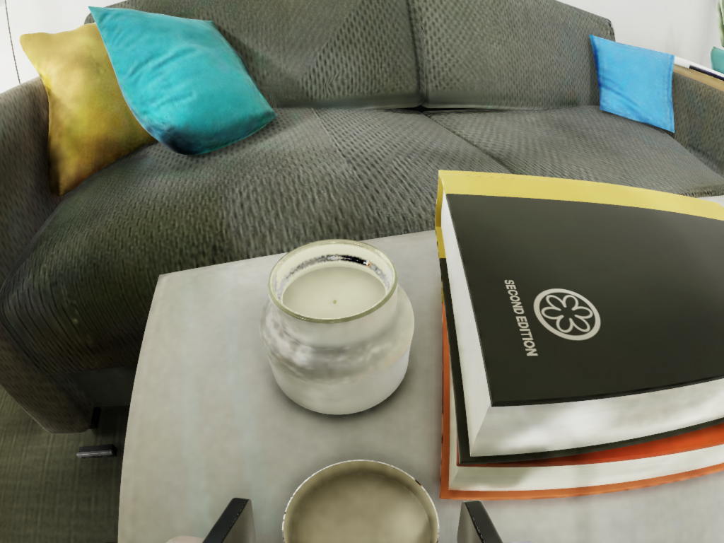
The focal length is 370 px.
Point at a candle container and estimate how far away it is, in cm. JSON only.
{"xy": [341, 359], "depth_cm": 15.6}
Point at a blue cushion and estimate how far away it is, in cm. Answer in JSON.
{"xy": [625, 93], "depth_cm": 79.5}
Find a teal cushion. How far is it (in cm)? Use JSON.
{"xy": [213, 95], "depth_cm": 47.8}
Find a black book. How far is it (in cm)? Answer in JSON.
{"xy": [618, 312], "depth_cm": 11.2}
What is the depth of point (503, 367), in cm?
9.9
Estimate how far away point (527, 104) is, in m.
0.904
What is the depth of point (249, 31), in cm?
65.8
